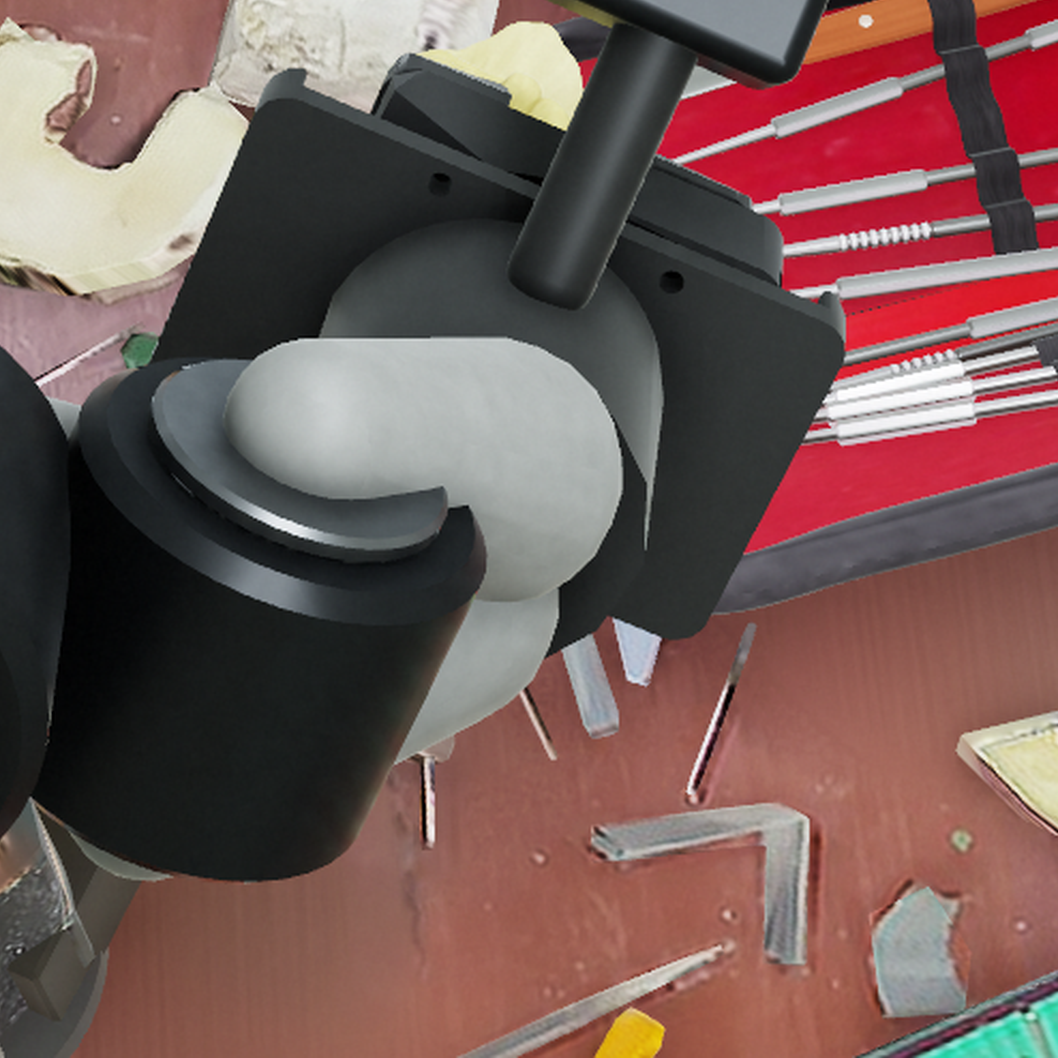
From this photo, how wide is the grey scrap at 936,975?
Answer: 19mm.
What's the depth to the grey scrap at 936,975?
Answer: 697mm.
